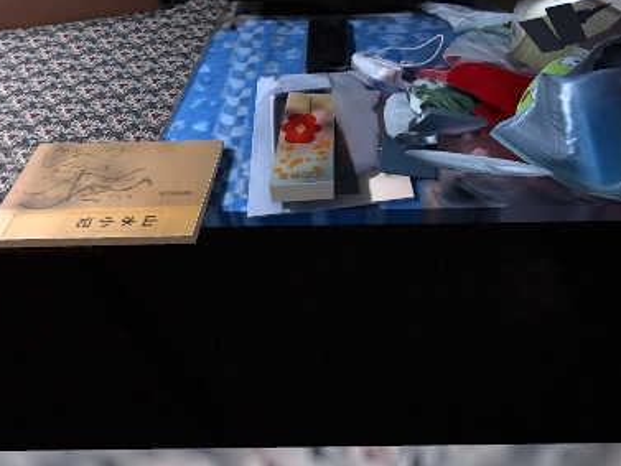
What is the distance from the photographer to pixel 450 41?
837 millimetres

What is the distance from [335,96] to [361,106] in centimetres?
4.1

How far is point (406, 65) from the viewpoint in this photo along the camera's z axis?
79.5cm

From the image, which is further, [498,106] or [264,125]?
[264,125]

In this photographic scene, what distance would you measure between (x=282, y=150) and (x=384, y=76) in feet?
0.720

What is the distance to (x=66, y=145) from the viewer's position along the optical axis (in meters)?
0.773

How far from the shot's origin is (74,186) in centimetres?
71.7

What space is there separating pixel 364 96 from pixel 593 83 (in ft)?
1.285

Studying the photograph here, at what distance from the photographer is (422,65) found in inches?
32.16

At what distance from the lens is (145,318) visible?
0.876 metres

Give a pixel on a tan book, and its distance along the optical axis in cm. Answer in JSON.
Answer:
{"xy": [165, 193], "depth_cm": 69.3}

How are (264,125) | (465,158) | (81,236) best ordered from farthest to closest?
(264,125) → (81,236) → (465,158)

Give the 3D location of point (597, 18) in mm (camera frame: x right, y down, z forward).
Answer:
(371, -278, 655)

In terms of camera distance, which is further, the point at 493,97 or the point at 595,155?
the point at 493,97

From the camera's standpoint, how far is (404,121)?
0.701 m

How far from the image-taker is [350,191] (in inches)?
26.47

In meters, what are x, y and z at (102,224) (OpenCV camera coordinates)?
(-0.241, -0.012, 0.669)

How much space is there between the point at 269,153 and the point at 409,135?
19.3 cm

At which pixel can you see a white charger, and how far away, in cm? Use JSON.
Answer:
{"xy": [363, 66], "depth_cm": 80.8}

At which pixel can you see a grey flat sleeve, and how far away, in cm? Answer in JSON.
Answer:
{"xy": [363, 107], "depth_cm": 75.0}
